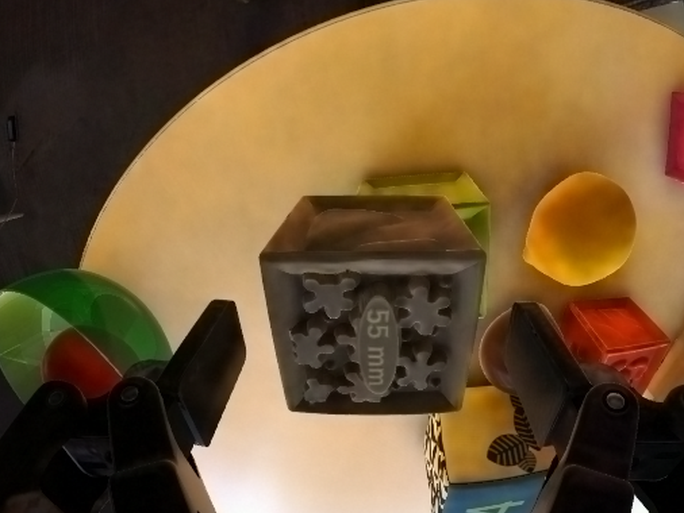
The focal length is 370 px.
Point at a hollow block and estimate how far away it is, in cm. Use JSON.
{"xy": [364, 346], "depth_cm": 9.2}
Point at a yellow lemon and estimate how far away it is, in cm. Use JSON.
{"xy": [584, 204], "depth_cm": 14.8}
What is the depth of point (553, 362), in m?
0.070
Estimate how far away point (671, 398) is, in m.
0.051
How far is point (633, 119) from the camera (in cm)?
17.4
